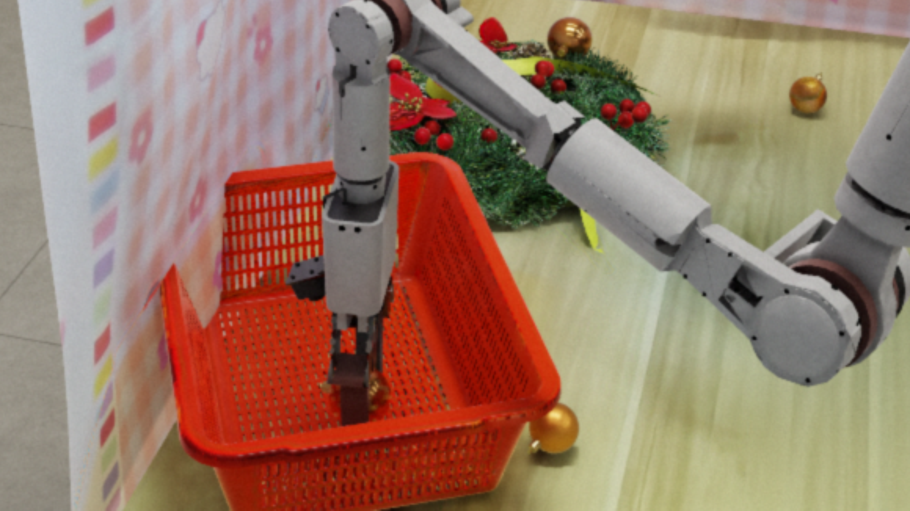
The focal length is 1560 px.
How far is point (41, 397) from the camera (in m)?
2.389
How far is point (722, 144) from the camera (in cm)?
163.0
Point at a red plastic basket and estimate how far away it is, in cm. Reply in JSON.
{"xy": [498, 366], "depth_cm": 121.3}
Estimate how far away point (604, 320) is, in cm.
137.0
